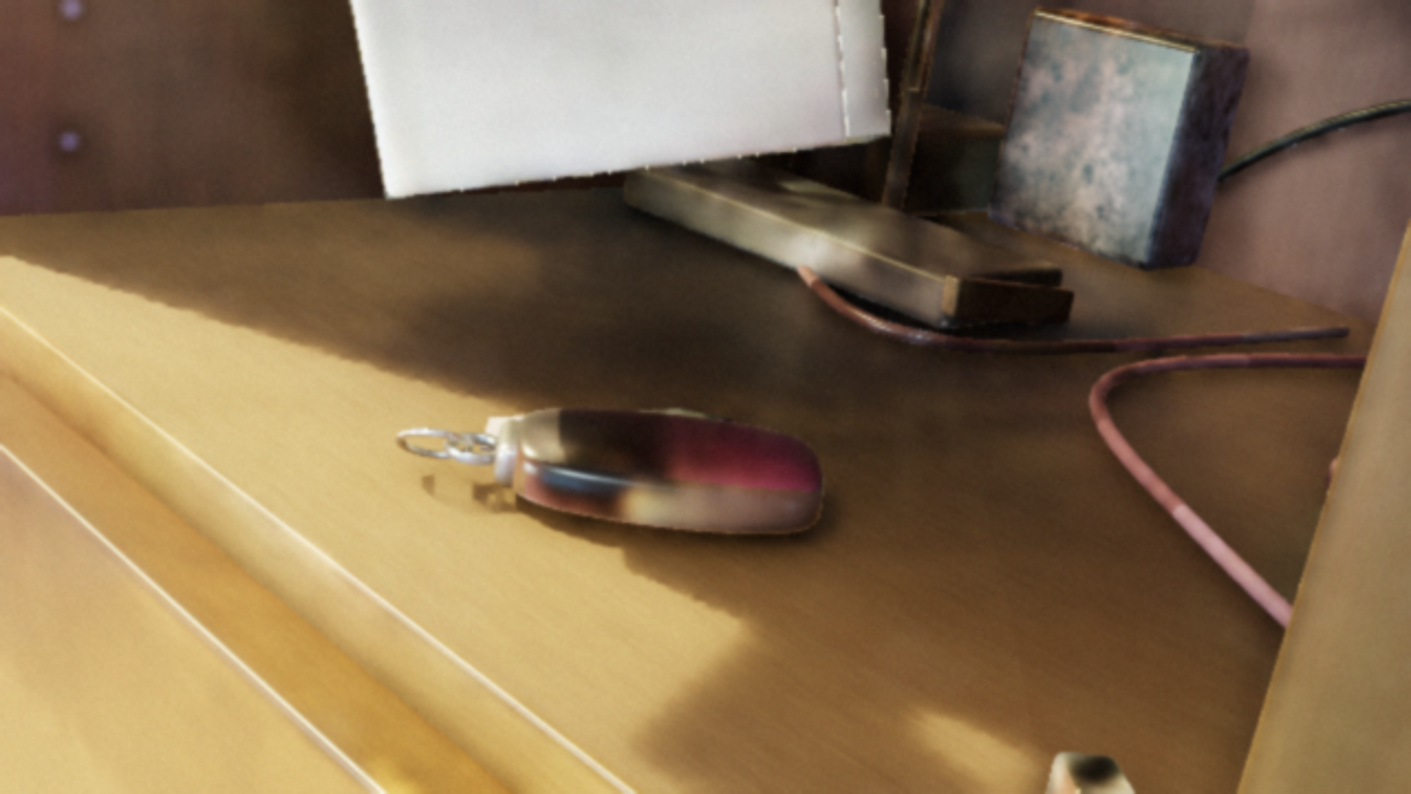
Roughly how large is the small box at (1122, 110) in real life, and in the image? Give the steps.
Real span: about 7.4 cm
Edge pixels: (1091, 253), (1142, 24)
Apparent span = sqrt((1142 - 1091)^2 + (253 - 24)^2) = 235 px
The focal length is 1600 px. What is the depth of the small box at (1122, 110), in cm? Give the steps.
Distance from the camera = focal length * real span / apparent span = 1600 * 7.4 / 235 = 50.4 cm
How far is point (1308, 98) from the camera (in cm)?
50.3
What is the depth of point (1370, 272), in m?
0.496
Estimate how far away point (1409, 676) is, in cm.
12.4
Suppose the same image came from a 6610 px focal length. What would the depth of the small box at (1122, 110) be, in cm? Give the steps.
Distance from the camera = focal length * real span / apparent span = 6610 * 7.4 / 235 = 208.1 cm
